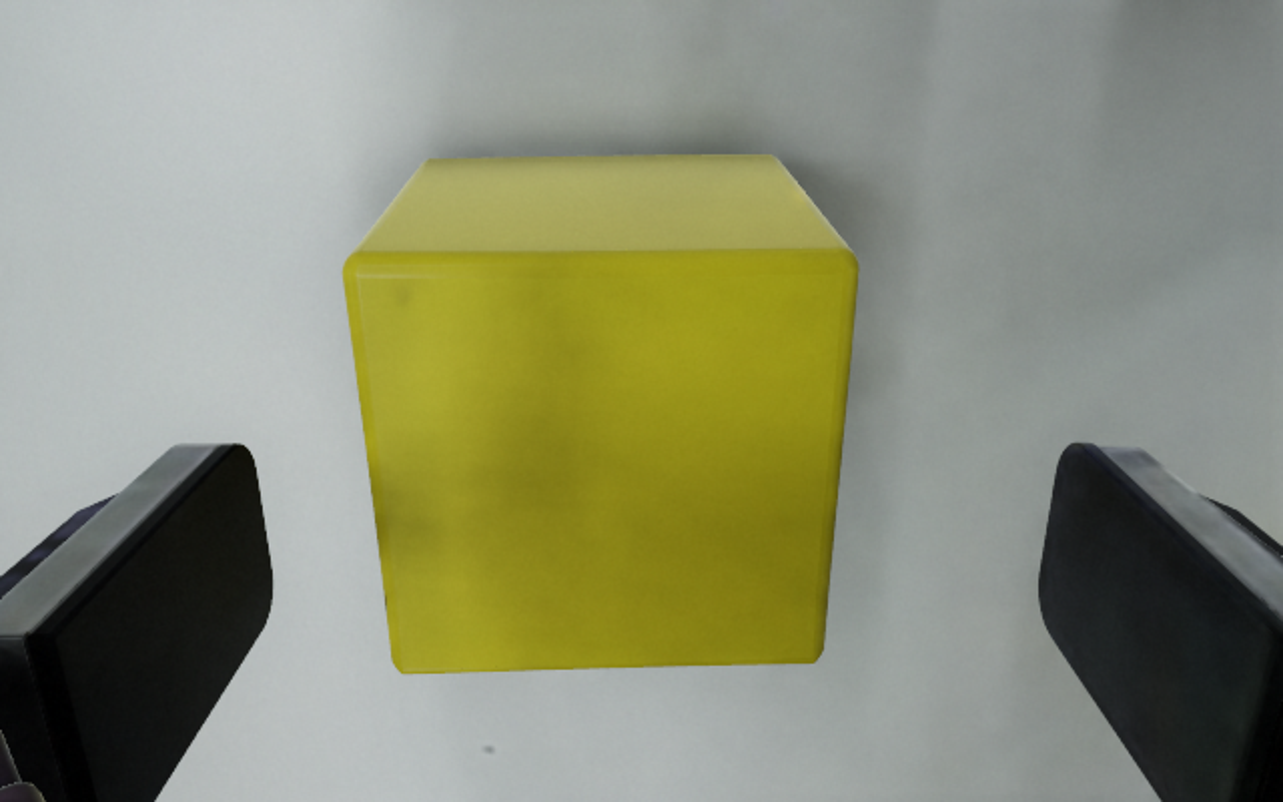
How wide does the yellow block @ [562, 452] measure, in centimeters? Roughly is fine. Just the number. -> 5
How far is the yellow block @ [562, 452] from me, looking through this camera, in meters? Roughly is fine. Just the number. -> 0.10
